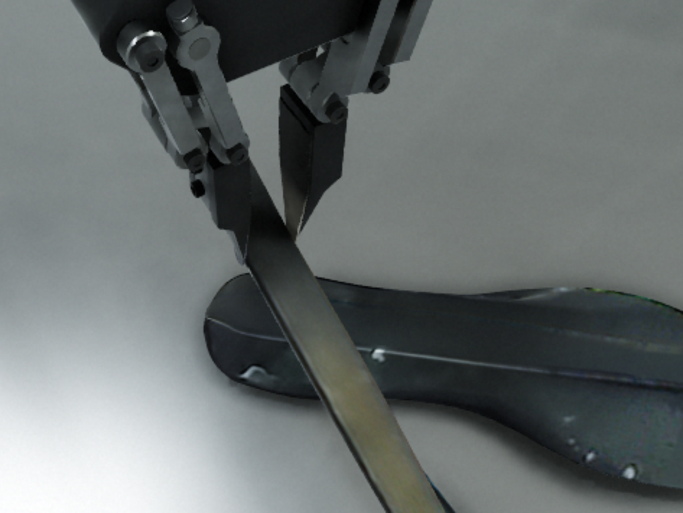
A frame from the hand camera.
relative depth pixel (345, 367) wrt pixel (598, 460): -8.5cm
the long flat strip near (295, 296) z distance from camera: 29.9cm
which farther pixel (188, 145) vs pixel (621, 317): pixel (621, 317)
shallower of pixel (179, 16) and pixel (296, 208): pixel (179, 16)
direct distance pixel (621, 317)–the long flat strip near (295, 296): 17.6cm
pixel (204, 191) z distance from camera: 26.5cm
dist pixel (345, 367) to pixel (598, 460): 13.8cm
